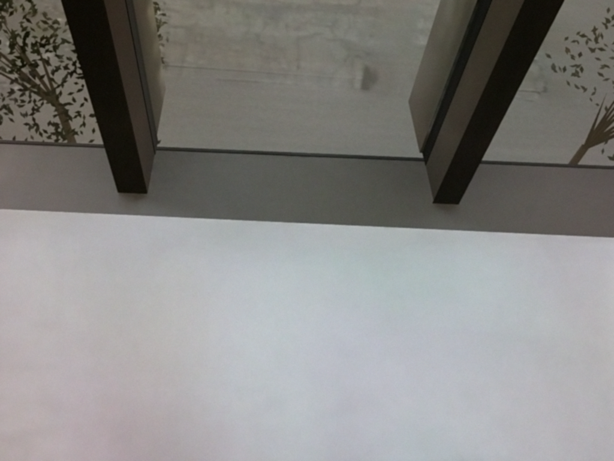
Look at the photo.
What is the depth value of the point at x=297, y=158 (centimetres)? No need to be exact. 137
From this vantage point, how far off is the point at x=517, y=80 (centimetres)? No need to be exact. 102
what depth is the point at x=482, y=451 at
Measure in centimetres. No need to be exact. 34
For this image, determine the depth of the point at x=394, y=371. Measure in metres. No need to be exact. 0.37
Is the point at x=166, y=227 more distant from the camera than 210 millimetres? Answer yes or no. yes
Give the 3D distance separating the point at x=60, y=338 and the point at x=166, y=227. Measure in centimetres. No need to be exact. 11
